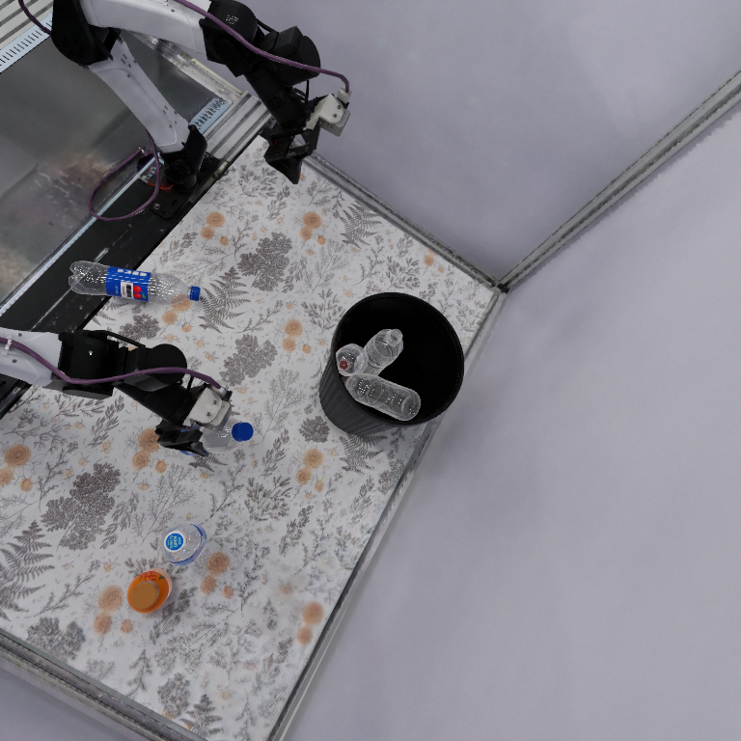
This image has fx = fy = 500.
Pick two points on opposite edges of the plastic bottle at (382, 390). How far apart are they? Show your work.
Actual span ≈ 6.2 cm
Edge pixels: (376, 408), (387, 380)
Span in the image = sqrt((387 - 376)^2 + (408 - 380)^2) = 30 px
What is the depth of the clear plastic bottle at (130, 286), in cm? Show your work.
Actual span ≈ 5.8 cm
Edge pixels: (128, 299), (133, 270)
Span in the image = sqrt((133 - 128)^2 + (299 - 270)^2) = 29 px
Distance = focal length * actual span / span in the image = 500 * 5.8 / 29 = 100.0 cm
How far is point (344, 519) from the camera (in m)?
1.02
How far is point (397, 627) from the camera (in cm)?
80.1
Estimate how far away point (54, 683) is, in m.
0.85
